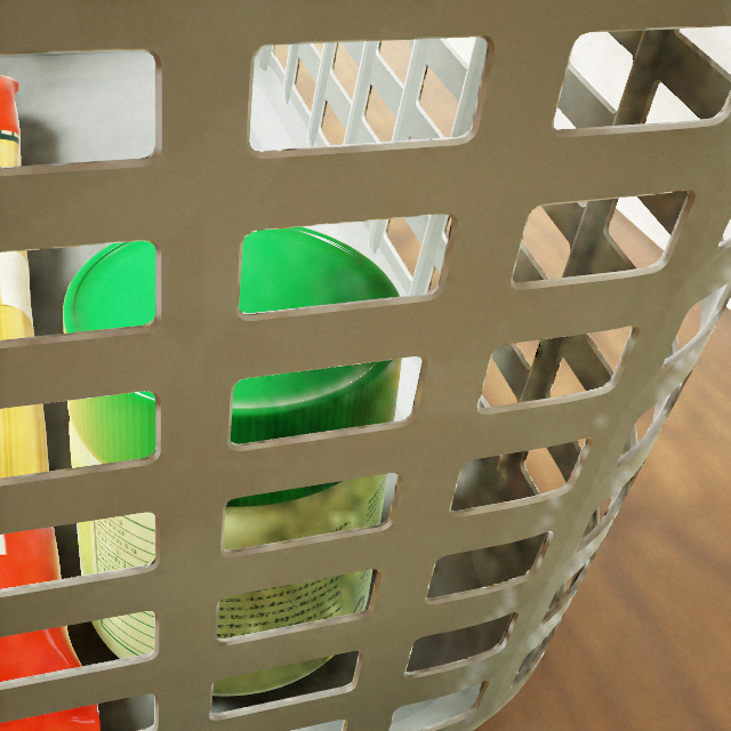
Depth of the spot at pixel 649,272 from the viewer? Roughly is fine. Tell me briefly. Close to 6 inches.
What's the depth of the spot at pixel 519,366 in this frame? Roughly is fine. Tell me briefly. About 11 inches.
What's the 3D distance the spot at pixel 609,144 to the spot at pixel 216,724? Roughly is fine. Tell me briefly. ~5 inches
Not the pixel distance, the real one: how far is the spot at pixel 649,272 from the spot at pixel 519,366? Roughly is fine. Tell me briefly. Roughly 5 inches in a straight line.
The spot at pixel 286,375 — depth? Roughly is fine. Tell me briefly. 8 inches, roughly.
